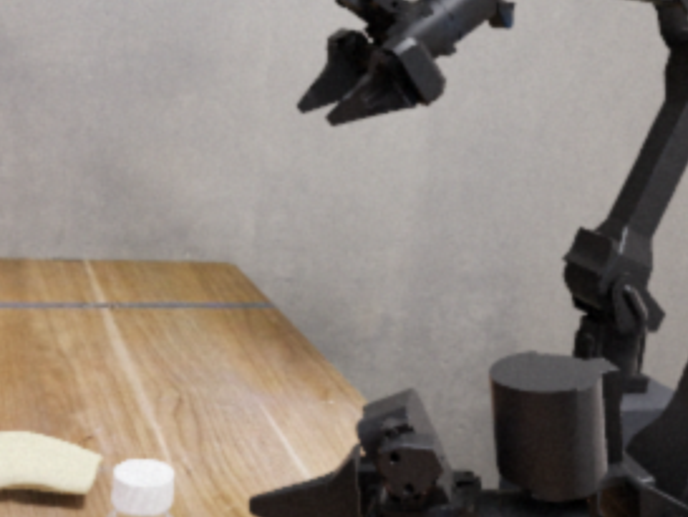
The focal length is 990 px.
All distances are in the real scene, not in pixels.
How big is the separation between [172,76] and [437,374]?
64.7 centimetres

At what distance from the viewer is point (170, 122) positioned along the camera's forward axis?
55.44 inches

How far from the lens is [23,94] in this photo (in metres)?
1.332

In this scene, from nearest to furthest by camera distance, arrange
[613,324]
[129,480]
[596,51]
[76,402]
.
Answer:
[129,480]
[76,402]
[613,324]
[596,51]

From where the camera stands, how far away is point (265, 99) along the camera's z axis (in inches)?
56.90

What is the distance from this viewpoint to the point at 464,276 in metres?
1.623

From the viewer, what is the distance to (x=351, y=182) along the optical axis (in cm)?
152.1

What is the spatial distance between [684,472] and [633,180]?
58.2cm

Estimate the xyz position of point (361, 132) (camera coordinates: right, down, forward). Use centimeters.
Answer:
(2.5, -19.1, 150.6)

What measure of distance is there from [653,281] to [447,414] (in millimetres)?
414

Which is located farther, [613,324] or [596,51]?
[596,51]

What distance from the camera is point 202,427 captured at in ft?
2.906

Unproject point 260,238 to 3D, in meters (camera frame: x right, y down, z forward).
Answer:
(-0.127, -0.031, 1.497)

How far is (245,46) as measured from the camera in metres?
1.415

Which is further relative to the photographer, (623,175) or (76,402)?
(623,175)

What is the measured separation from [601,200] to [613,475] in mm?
1166

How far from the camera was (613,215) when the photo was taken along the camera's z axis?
110.0 centimetres
